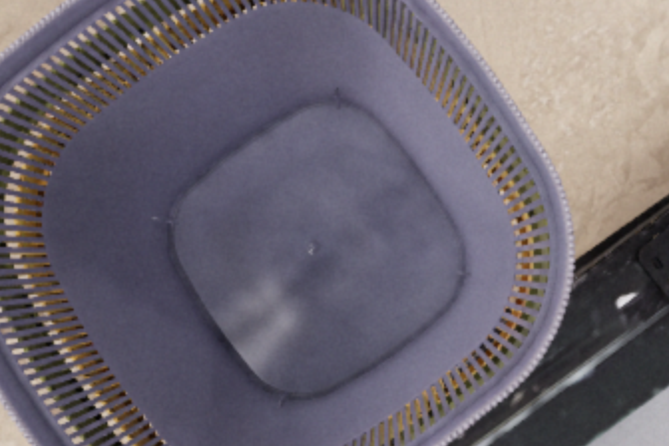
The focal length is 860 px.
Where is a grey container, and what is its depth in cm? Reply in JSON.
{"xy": [271, 293], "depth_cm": 65.5}
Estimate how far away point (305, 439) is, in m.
0.518
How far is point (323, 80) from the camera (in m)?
0.618
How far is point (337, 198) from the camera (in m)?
0.657
